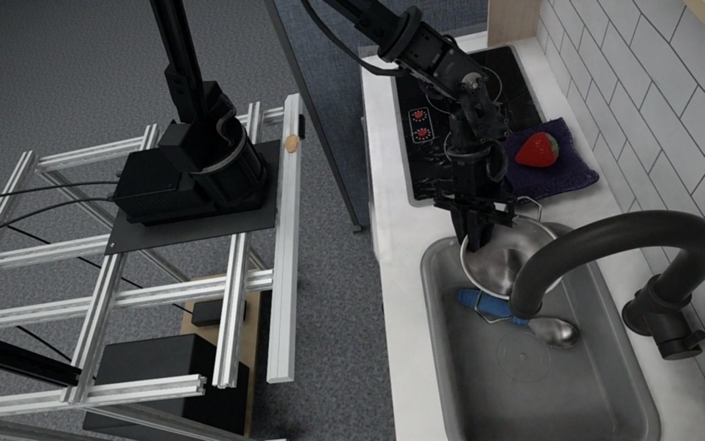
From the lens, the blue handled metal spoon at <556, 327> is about 48.4 cm away.
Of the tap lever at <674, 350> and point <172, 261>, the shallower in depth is the tap lever at <674, 350>.
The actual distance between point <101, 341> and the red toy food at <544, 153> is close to 59.4 cm.
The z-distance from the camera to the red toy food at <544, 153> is 48.5 cm.
